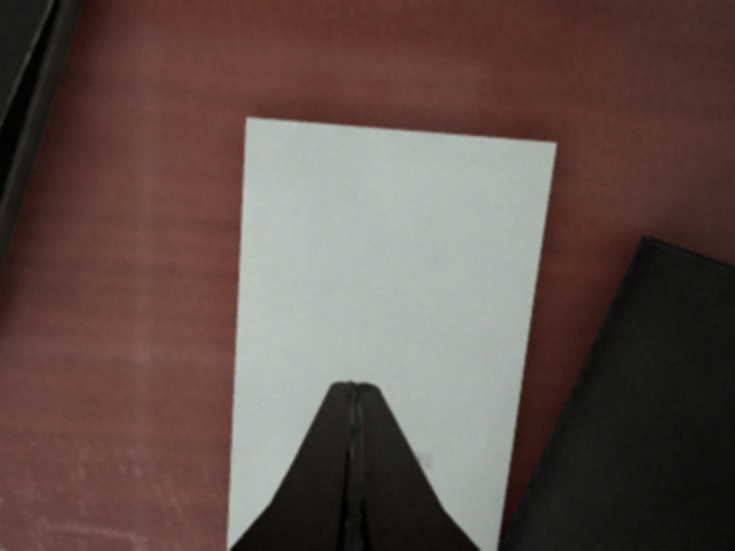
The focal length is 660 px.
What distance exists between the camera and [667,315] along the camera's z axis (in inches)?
5.55

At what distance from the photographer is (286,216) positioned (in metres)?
0.151

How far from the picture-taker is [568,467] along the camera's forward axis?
6.21 inches

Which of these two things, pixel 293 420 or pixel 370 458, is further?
pixel 293 420

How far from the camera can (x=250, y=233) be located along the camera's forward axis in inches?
5.94

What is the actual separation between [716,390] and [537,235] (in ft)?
0.171

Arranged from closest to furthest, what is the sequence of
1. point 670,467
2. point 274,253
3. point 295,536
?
point 295,536 → point 670,467 → point 274,253

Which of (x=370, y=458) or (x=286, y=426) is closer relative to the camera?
(x=370, y=458)

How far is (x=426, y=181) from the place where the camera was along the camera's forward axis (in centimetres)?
15.1

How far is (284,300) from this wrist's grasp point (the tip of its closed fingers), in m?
0.060

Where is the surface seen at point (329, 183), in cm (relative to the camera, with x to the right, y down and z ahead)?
(-0.9, -2.1, 15.0)

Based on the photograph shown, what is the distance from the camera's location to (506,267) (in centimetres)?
15.8

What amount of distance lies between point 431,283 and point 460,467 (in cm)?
4.9

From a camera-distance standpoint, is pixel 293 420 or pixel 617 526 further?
pixel 293 420

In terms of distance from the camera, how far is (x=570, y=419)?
16.4 cm

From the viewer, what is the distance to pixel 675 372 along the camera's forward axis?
132 millimetres

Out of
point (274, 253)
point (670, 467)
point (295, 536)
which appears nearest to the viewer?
point (295, 536)

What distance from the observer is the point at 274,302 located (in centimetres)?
15.5

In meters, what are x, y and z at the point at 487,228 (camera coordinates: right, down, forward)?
(0.028, -0.011, 0.155)

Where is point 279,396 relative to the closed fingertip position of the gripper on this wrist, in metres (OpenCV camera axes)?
(-0.018, 0.008, 0.060)

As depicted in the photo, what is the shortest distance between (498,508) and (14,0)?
157mm

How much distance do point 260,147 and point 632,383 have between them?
0.314 ft

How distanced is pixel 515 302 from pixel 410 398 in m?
0.034

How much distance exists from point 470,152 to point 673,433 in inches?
2.80

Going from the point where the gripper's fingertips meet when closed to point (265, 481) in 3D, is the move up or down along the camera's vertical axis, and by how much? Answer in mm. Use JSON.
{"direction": "down", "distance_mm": 30}

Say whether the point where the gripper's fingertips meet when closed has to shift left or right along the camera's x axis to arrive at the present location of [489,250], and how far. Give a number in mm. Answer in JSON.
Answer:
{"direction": "right", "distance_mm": 32}

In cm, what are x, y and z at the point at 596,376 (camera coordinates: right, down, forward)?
(5.4, 2.4, 15.9)
